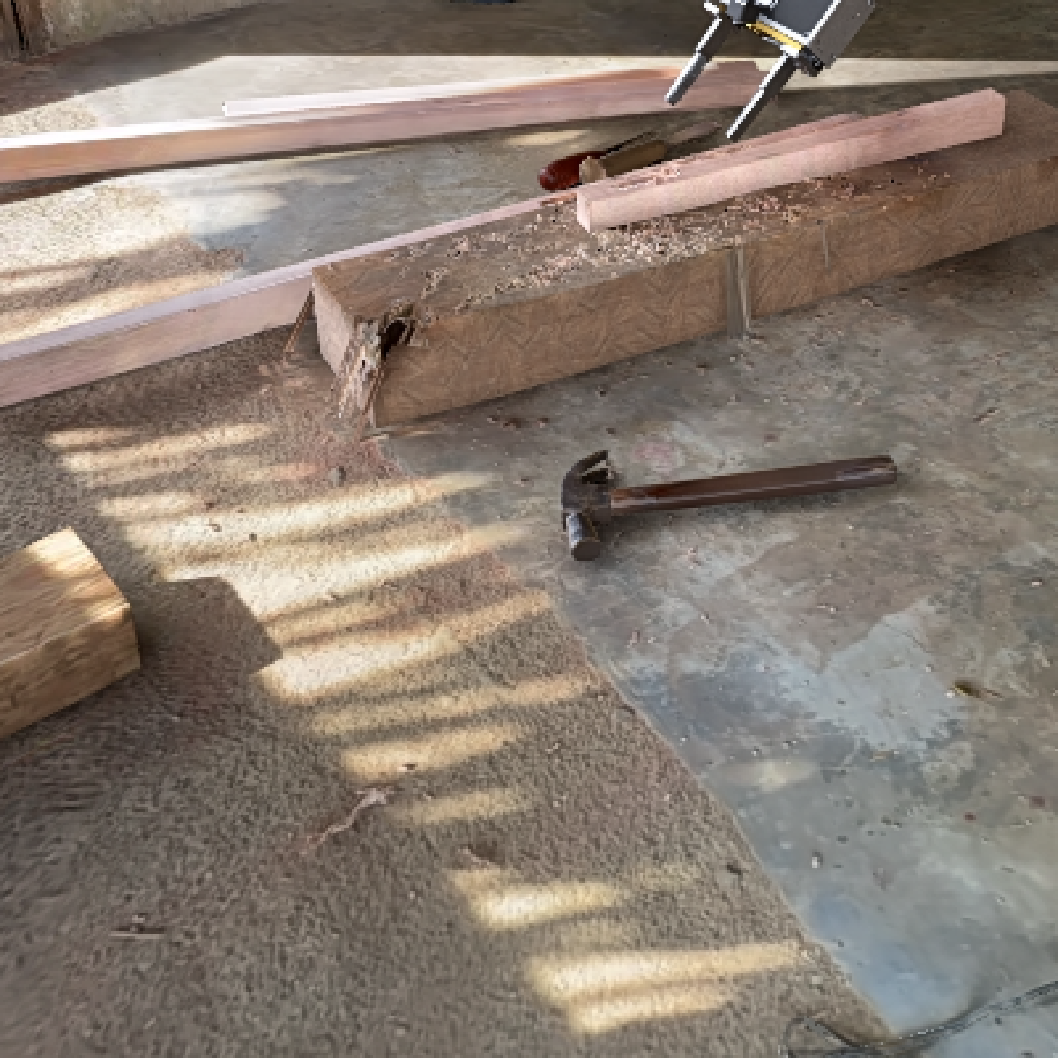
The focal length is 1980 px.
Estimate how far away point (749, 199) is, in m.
2.013
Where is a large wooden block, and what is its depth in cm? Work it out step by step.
Location: (503, 302)
Edges: (320, 354), (729, 247)
Apparent size = √((729 - 320)² + (354 - 247)²) = 423 px
True size ≈ 40.7 cm
Depth = focal length · true size / apparent size = 1980 · 40.7 / 423 = 190.5 cm
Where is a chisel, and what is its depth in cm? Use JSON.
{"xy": [612, 165], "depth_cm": 220.4}
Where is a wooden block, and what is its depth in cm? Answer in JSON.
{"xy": [1, 636], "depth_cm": 152.7}
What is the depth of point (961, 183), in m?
2.069
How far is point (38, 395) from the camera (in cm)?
188.9
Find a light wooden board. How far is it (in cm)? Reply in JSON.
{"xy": [281, 130], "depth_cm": 225.7}
